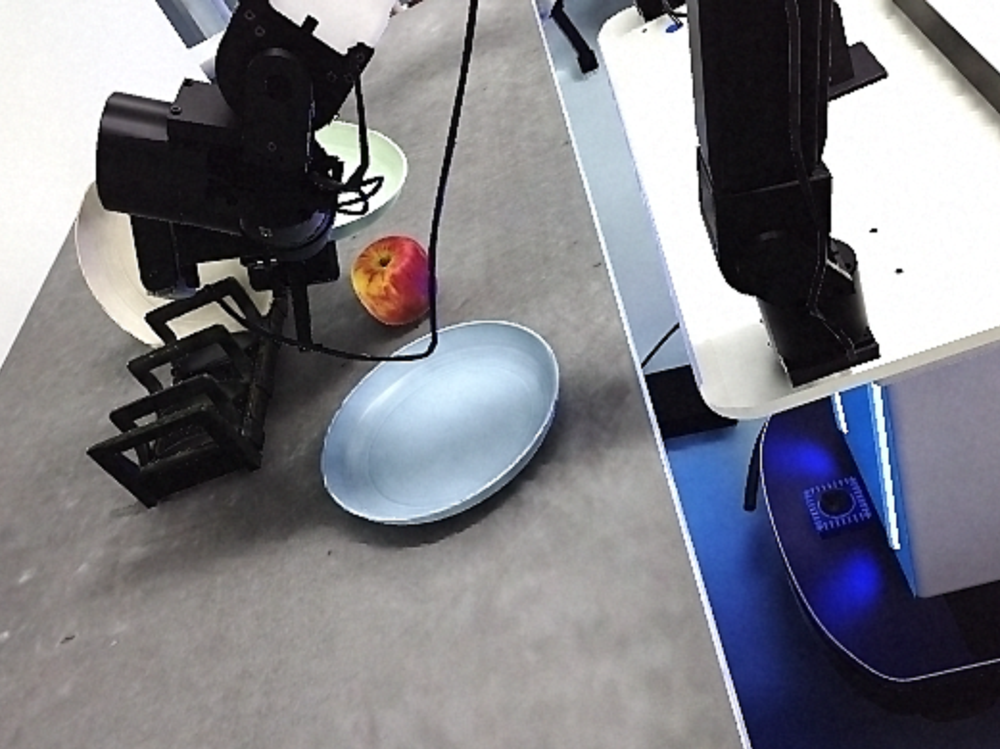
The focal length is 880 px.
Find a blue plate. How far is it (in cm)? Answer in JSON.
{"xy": [434, 456], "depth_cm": 65.9}
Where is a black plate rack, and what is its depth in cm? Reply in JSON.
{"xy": [221, 427], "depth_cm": 71.1}
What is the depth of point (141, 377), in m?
0.812
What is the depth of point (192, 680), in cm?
62.0
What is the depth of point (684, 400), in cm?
157.2
